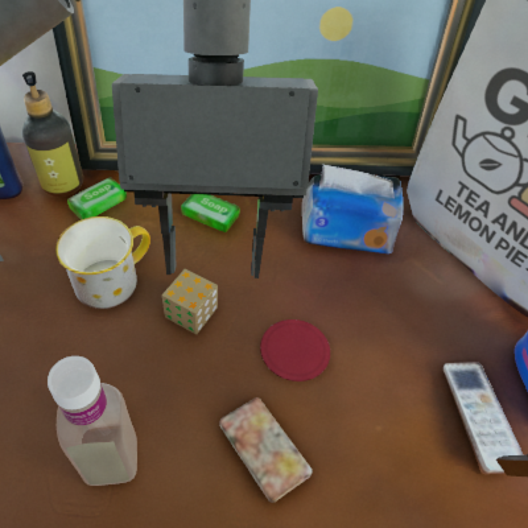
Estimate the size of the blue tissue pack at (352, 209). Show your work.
Real size ≈ 14.4 cm
Edges: (302, 202), (402, 216)
Size in the image = sqrt((402 - 302)^2 + (216 - 202)^2) = 101 px
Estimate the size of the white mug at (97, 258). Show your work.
Real size ≈ 12.3 cm
Edges: (83, 303), (111, 217)
Size in the image = sqrt((111 - 83)^2 + (303 - 217)^2) = 90 px
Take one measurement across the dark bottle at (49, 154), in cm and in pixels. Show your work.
Real size ≈ 7.1 cm
Edges: (30, 160), (75, 147)
Size in the image = sqrt((75 - 30)^2 + (160 - 147)^2) = 47 px
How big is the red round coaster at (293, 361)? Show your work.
Real size ≈ 9.1 cm
Edges: (260, 350), (330, 350)
Size in the image = 330 - 260 = 70 px
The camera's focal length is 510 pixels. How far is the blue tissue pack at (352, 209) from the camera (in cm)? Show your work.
Depth = focal length * real size / size in the image = 510 * 14.4 / 101 = 72.7 cm
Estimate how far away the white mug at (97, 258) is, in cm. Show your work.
Depth = focal length * real size / size in the image = 510 * 12.3 / 90 = 69.7 cm
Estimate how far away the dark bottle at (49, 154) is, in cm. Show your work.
Depth = focal length * real size / size in the image = 510 * 7.1 / 47 = 77.0 cm
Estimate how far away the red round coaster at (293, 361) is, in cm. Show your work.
Depth = focal length * real size / size in the image = 510 * 9.1 / 70 = 66.3 cm
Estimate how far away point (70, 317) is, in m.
0.701
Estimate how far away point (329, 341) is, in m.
0.678
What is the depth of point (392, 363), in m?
0.657
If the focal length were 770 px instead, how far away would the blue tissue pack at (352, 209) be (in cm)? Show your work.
Depth = focal length * real size / size in the image = 770 * 14.4 / 101 = 109.8 cm
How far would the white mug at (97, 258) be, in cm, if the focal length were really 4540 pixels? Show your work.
Depth = focal length * real size / size in the image = 4540 * 12.3 / 90 = 620.5 cm
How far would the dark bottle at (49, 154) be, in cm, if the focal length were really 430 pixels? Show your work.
Depth = focal length * real size / size in the image = 430 * 7.1 / 47 = 65.0 cm
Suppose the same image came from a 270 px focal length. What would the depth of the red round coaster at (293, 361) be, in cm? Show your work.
Depth = focal length * real size / size in the image = 270 * 9.1 / 70 = 35.1 cm
